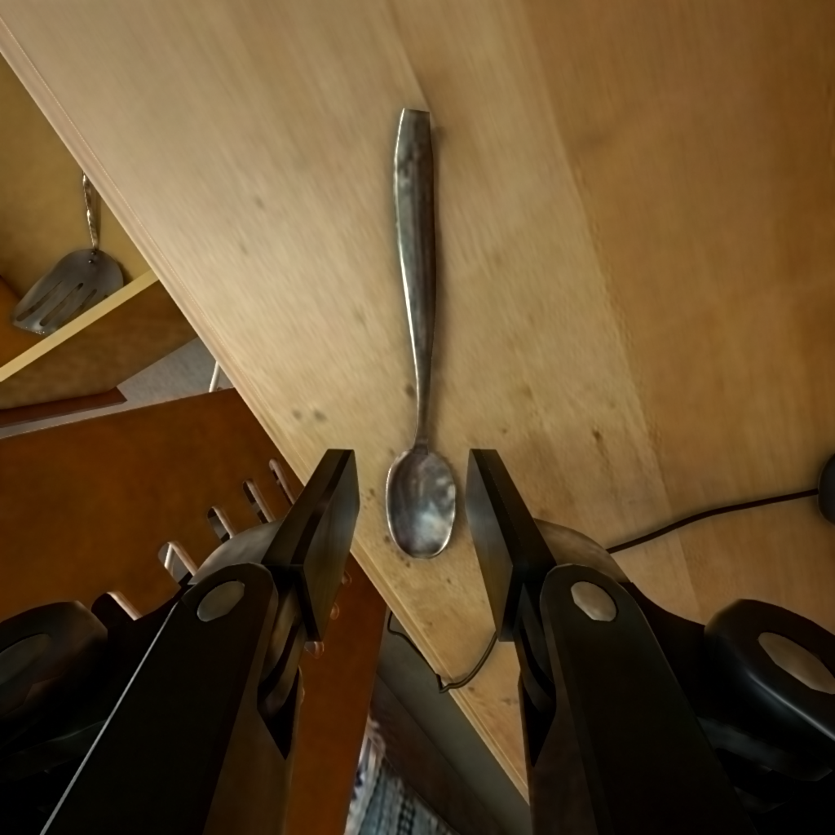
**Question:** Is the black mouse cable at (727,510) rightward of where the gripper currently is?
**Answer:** Yes.

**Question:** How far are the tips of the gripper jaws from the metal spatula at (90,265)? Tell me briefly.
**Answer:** Estimated at 40.8 centimetres.

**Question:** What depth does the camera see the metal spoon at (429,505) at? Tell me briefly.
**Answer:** Roughly 15.8 centimetres.

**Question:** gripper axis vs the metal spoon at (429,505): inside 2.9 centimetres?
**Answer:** No.

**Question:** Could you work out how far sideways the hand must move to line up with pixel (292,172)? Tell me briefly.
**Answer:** That's 5.3 centimetres left.

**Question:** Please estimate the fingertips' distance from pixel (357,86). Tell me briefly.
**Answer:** Approximately 15.6 centimetres.

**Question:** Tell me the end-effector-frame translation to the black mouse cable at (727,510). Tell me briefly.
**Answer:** Move 18.4 centimetres right, 6.6 centimetres down and 5.8 centimetres forward.

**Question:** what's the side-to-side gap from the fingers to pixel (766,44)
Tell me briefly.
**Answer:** Just about 13.9 centimetres right.

